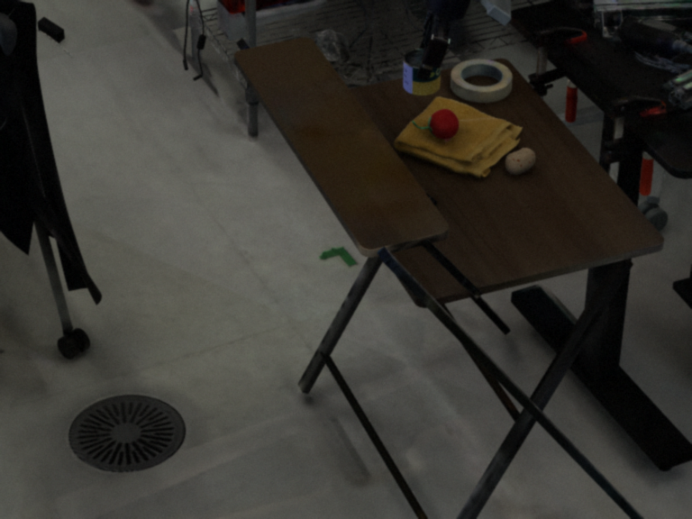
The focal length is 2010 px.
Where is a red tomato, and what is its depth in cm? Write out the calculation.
Position in the image: (438, 122)
Edges: (431, 133), (443, 109)
Size in the image = sqrt((443 - 431)^2 + (133 - 109)^2) = 27 px
True size: about 4.7 cm
Distance = focal length * true size / size in the image = 2010 * 4.7 / 27 = 349.9 cm
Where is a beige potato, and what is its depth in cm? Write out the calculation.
Position in the image: (514, 161)
Edges: (506, 167), (535, 155)
Size in the image = sqrt((535 - 506)^2 + (167 - 155)^2) = 31 px
True size: about 5.5 cm
Distance = focal length * true size / size in the image = 2010 * 5.5 / 31 = 356.6 cm
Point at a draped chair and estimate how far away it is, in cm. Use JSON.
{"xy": [19, 135], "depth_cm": 378.6}
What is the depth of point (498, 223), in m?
3.360
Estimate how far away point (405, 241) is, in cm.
310.3
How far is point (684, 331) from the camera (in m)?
4.260
